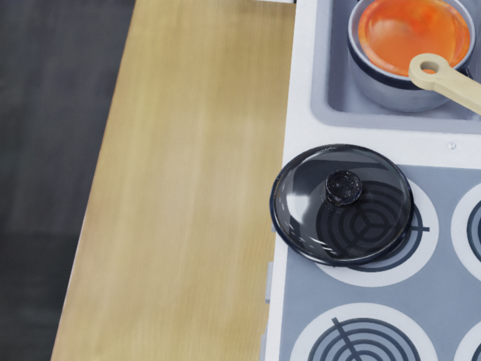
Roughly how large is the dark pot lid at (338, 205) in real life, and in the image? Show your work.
True span ≈ 12.2 cm
Edges: (269, 205), (414, 205)
Apparent span = 414 - 269 = 145 px
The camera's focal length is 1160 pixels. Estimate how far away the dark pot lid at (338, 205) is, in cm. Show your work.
Distance = focal length · true span / apparent span = 1160 · 12.2 / 145 = 97.6 cm
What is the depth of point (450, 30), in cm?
115.8
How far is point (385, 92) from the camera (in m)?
1.112
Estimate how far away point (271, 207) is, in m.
0.978
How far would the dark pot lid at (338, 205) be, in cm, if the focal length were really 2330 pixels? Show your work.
Distance = focal length · true span / apparent span = 2330 · 12.2 / 145 = 196.0 cm
